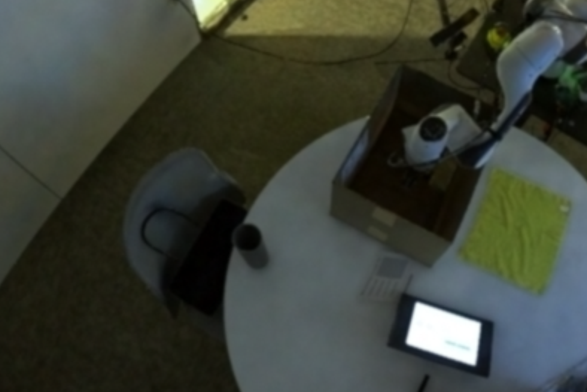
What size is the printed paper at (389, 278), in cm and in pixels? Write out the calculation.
Physical span ≈ 15.7 cm
Opposite edges: (379, 301), (401, 255)
Apparent span = sqrt((401 - 379)^2 + (301 - 255)^2) = 51 px
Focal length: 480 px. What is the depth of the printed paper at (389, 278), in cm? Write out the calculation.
Depth = focal length * physical span / apparent span = 480 * 15.7 / 51 = 147.8 cm
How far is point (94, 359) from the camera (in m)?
1.84
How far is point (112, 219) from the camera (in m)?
2.14
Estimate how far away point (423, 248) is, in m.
1.32
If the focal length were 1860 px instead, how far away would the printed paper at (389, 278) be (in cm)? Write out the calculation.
Depth = focal length * physical span / apparent span = 1860 * 15.7 / 51 = 572.6 cm
